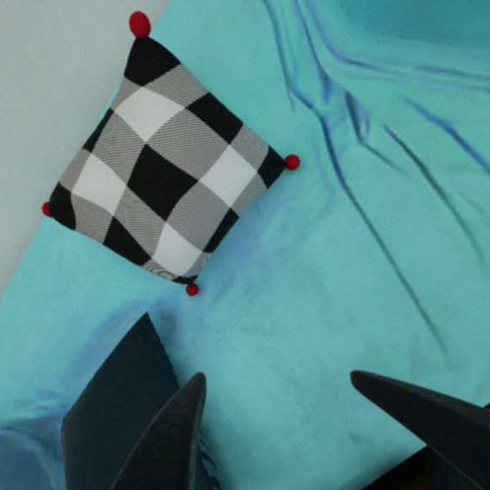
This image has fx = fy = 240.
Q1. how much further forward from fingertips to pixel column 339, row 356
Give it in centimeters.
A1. 28.1

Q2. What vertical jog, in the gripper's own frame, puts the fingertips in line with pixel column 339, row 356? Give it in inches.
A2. down: 3.1

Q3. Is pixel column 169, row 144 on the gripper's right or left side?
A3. left

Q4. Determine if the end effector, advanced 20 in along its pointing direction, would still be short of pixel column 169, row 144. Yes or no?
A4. no

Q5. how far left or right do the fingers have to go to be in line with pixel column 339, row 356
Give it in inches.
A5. right: 6.9

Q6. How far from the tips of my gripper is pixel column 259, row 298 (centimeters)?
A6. 38.2

